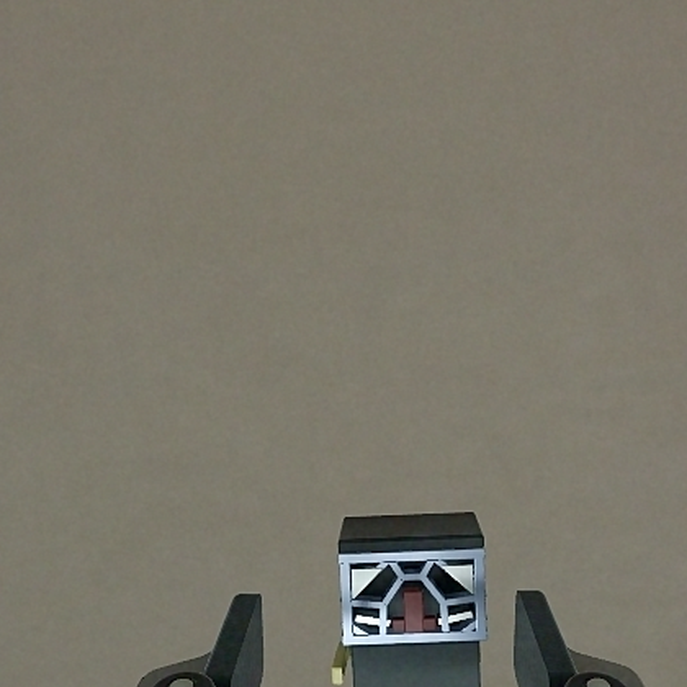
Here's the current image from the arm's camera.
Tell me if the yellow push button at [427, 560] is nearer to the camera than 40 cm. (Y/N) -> Y
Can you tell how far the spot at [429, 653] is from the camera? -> The depth is 18.2 cm.
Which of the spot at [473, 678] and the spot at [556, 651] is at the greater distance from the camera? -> The spot at [473, 678] sits farther back.
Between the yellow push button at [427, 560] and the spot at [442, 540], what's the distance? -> 0.6 cm
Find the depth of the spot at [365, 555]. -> 18.3 cm.
